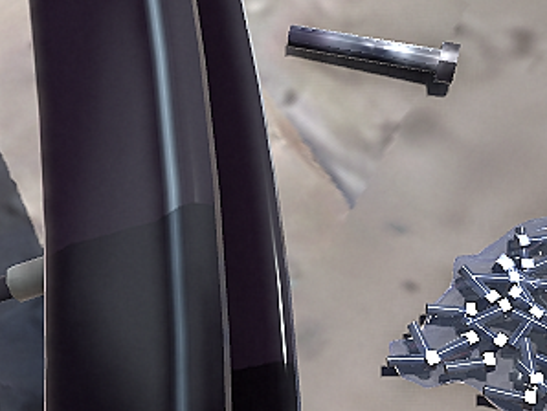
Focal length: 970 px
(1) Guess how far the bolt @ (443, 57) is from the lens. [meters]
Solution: 0.265 meters.
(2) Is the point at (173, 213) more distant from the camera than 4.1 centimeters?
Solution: Yes.
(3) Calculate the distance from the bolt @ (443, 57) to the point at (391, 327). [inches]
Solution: 2.9 inches.
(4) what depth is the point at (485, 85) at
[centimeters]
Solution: 27.4 centimeters.
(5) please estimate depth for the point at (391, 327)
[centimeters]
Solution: 24.4 centimeters.
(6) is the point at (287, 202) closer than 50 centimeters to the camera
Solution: Yes.
